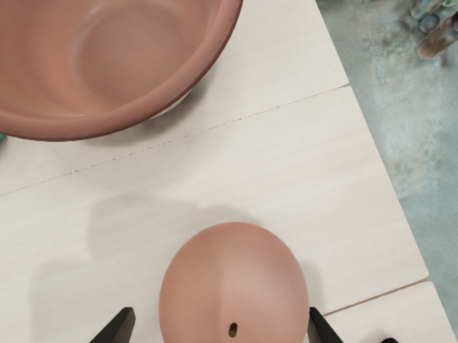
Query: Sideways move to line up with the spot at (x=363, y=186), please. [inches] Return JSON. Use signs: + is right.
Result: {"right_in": 3.9}
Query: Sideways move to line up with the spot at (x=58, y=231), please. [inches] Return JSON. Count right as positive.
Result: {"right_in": -4.6}
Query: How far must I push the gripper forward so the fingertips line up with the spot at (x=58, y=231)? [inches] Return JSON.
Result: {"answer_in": 1.9}
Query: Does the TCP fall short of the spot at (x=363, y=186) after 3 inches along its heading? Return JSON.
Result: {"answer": false}
